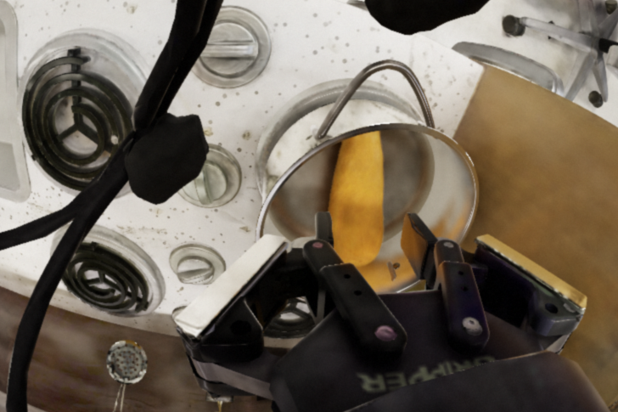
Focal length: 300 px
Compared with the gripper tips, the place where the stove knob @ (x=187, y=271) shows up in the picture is lower.
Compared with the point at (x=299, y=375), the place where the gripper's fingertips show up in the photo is higher.
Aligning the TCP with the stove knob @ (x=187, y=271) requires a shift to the left.
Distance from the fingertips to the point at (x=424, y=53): 12.5 cm.
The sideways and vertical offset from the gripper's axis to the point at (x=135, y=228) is 18.4 cm to the left and 3.2 cm down.
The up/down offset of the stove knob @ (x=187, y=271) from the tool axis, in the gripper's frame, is 7.6 cm down.
